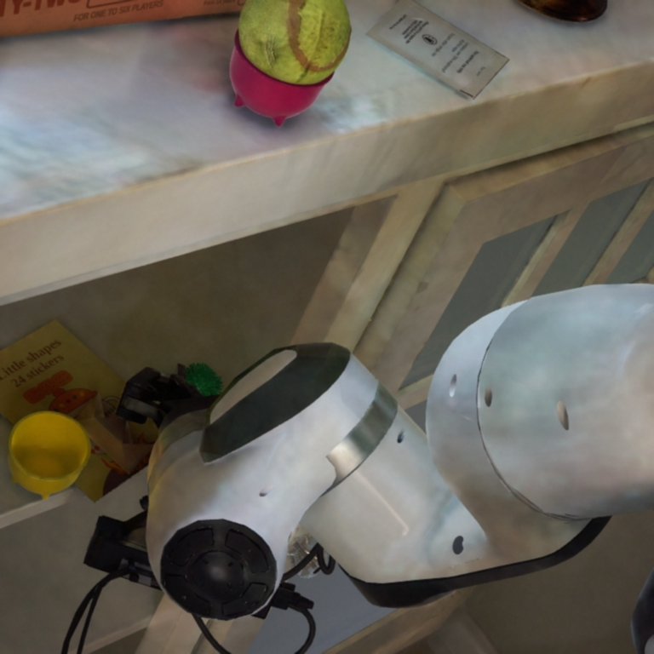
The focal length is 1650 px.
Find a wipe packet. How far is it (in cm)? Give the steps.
Location: (420, 43)
Edge pixels: (385, 15), (492, 79)
Span in the image = sqrt((492 - 385)^2 + (79 - 15)^2) = 125 px
Actual span: about 8.1 cm
Depth = focal length * actual span / span in the image = 1650 * 8.1 / 125 = 106.9 cm
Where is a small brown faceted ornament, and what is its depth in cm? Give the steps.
Location: (115, 444)
Edge pixels: (86, 406), (141, 460)
Span in the image = sqrt((141 - 86)^2 + (460 - 406)^2) = 77 px
Actual span: about 6.0 cm
Depth = focal length * actual span / span in the image = 1650 * 6.0 / 77 = 128.6 cm
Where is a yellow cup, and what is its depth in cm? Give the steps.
Location: (60, 453)
Edge pixels: (25, 488), (66, 415)
Span in the image = sqrt((66 - 25)^2 + (488 - 415)^2) = 84 px
Actual span: about 6.2 cm
Depth = focal length * actual span / span in the image = 1650 * 6.2 / 84 = 121.8 cm
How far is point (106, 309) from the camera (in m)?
1.350
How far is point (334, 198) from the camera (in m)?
1.012
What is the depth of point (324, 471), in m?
0.976
